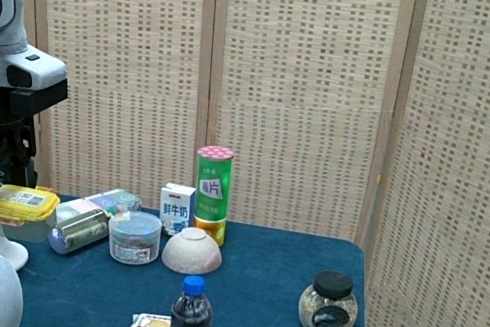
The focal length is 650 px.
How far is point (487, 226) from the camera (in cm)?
128.1
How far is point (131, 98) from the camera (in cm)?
165.4
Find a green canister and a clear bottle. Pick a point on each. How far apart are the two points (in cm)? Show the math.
Green canister: at (214, 214), depth ≈ 130.8 cm
Clear bottle: at (79, 232), depth ≈ 126.8 cm
Offset in the image plane ≈ 26.7 cm
Depth offset = 130.8 - 126.8 = 4.0 cm
Distance = sqrt(offset in the image plane^2 + depth offset^2) = sqrt(26.7^2 + 4.0^2) = 27.0 cm
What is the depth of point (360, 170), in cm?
154.4
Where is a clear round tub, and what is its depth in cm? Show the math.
Pixel: (143, 251)
Opposite edges: (110, 246), (159, 248)
Span in the image = sqrt((159 - 110)^2 + (248 - 246)^2) = 49 px
Actual span ≈ 9.6 cm
Depth = focal length * actual span / span in the image = 650 * 9.6 / 49 = 127.3 cm
